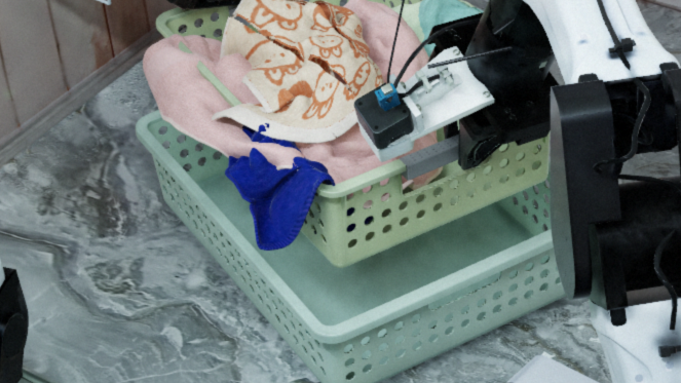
Along the camera's viewing axis, how much farther is the cream towel seen at [298, 47] than point [601, 110]?
Answer:
0.43 m
Would you say point [119, 156] is behind the blue towel seen at [272, 207], depth-wise, from the camera's view?
Answer:
Yes
does point [552, 101] exceed 0.9 m in distance from the camera
Answer:
Yes
What's the camera's distance to point [364, 243]?
Answer:
1.48 m
What is the depth value of point [424, 164]?
Answer:
1.45 m
Quick one: depth of point [85, 254]?
Answer:
1.70 m
Depth of point [414, 350] from the viewer?
Answer:
1.54 m
